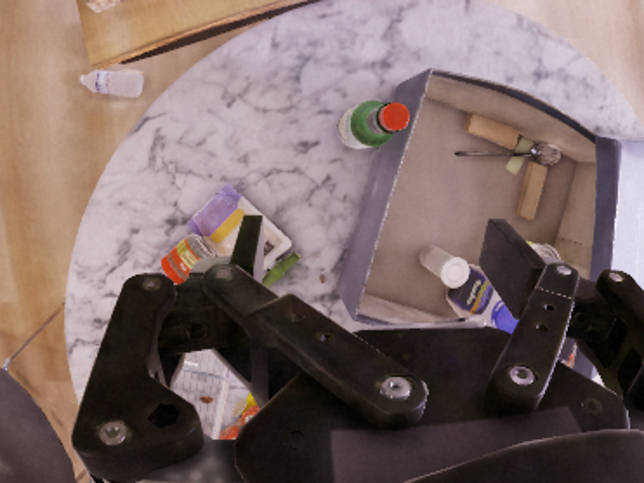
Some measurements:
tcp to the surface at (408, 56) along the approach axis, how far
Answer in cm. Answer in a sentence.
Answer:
Counting only the direction the gripper points, the surface at (408, 56) is ahead of the jaw tips by 39.4 cm.
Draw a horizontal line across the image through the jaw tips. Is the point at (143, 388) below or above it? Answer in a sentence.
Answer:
The point at (143, 388) appears below the jaw tips in the image.
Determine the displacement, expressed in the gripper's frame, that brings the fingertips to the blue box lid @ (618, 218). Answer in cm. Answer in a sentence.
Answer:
The TCP reaches the blue box lid @ (618, 218) after a tool-frame translation of 34.8 cm to the right, 10.5 cm down and 21.6 cm forward.
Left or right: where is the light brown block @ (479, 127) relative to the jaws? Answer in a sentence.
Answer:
The light brown block @ (479, 127) lies to the gripper's right.
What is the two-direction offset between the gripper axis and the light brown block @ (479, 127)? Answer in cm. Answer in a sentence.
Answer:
To line the gripper up with the light brown block @ (479, 127) in its own frame, it should move 20.3 cm to the right and 4.0 cm down.
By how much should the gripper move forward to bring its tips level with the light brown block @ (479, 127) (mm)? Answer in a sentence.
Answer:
The remaining forward travel before the fingers are even with the light brown block @ (479, 127) is 355 mm.
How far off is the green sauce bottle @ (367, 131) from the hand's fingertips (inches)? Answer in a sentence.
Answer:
Measured at the fingertips, my distance to the green sauce bottle @ (367, 131) is 10.1 in.
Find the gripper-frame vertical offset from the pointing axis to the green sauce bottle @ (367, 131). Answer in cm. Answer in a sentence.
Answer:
The TCP, moving up or down in the end effector's frame to center on the green sauce bottle @ (367, 131), needs to go 2.4 cm down.
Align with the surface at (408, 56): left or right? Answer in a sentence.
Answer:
For alignment with the surface at (408, 56), the direction of travel is right.
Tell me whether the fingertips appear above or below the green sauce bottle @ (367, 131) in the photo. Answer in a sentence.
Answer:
In the photo, the fingertips are below the green sauce bottle @ (367, 131).
